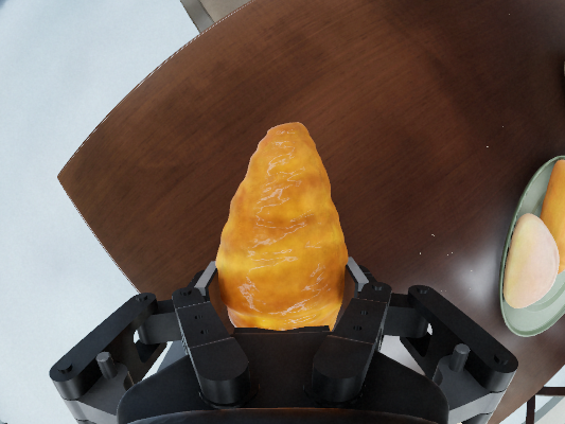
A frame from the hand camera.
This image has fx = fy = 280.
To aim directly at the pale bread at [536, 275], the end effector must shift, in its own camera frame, down.
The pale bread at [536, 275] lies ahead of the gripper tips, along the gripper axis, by 5.1 cm.
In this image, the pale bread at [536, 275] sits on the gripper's right.
